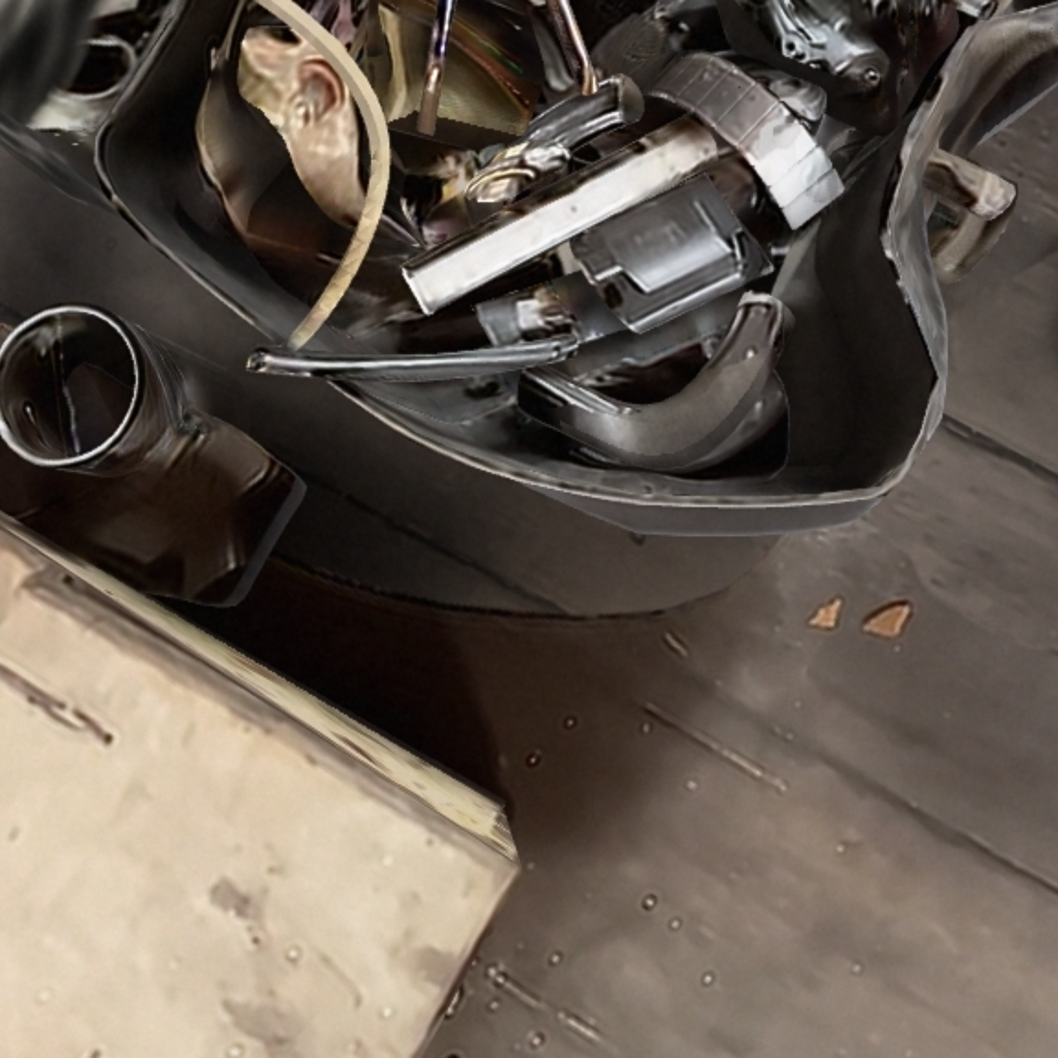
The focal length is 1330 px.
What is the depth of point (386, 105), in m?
0.589
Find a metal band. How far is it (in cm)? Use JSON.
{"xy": [693, 87], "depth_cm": 57.2}
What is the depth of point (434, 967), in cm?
52.4
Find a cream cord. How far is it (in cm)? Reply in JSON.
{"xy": [353, 70], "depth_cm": 41.3}
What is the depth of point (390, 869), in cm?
53.2
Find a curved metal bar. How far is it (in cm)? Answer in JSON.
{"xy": [752, 337], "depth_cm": 56.6}
